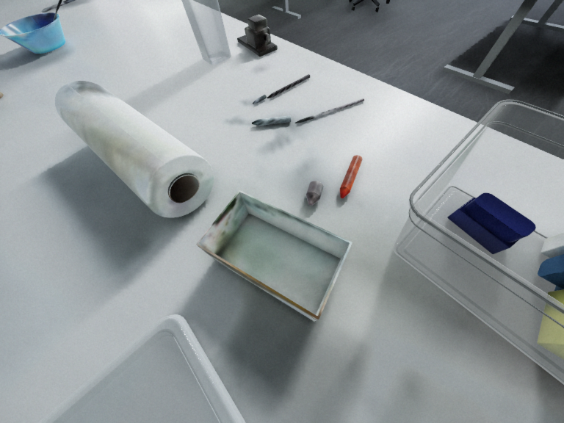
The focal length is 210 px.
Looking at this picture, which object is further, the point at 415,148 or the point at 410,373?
the point at 415,148

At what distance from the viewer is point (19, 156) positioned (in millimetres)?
420

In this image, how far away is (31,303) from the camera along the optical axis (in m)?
0.269

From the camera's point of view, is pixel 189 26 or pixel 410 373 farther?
pixel 189 26

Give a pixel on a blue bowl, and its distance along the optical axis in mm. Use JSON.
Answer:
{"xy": [47, 40], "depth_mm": 648}

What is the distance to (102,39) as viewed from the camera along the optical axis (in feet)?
2.284

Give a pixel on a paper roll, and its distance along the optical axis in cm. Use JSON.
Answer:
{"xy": [172, 167], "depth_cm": 25.1}

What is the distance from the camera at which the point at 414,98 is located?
41.8 centimetres

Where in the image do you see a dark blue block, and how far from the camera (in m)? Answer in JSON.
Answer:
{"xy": [493, 215], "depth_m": 0.232}

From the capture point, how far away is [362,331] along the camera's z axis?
0.226 m

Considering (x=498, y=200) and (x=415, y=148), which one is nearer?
(x=498, y=200)

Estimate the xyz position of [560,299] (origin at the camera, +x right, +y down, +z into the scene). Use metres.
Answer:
(0.287, 0.090, 0.211)

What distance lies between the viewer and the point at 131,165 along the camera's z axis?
25.4 cm

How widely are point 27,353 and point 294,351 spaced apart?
0.311m

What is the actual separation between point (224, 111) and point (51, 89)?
1.689 ft

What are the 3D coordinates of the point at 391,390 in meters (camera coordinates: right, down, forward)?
(0.106, 0.174, 0.200)

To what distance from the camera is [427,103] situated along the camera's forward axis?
1.335 ft

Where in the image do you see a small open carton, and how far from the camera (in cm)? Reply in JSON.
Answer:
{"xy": [270, 260], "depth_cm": 27.0}

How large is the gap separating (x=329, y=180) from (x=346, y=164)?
0.045 metres

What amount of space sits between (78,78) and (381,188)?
32.75 inches

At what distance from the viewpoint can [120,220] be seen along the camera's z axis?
323 mm
